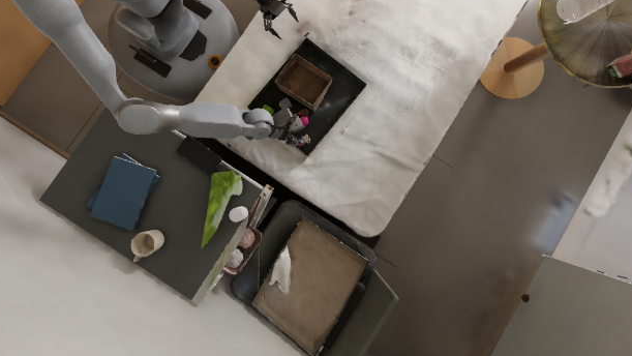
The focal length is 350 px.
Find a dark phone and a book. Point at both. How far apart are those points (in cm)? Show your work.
Dark phone: at (189, 144), depth ≈ 123.9 cm
Book: at (126, 208), depth ≈ 118.9 cm
Gap across the image ≈ 29.6 cm
Depth gap = 123.9 - 118.9 = 5.0 cm
Total distance = √(gap across the image² + depth gap²) = √(29.6² + 5.0²) = 30.0 cm
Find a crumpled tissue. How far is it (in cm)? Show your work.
Pixel: (281, 268)
Edges: (278, 282), (286, 245)
Size in the image = √((286 - 278)² + (282 - 245)²) = 38 px
Actual size ≈ 15.2 cm
Distance = focal length × actual size / size in the image = 350 × 15.2 / 38 = 140.0 cm
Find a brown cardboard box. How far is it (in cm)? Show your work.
Pixel: (298, 69)
Edges: (283, 68), (323, 95)
Size in the image = √((323 - 283)² + (95 - 68)²) = 48 px
Actual size ≈ 20.2 cm
Distance = focal length × actual size / size in the image = 350 × 20.2 / 48 = 147.3 cm
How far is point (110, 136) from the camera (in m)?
1.239
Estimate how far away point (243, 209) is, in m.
1.176
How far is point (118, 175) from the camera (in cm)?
119.8
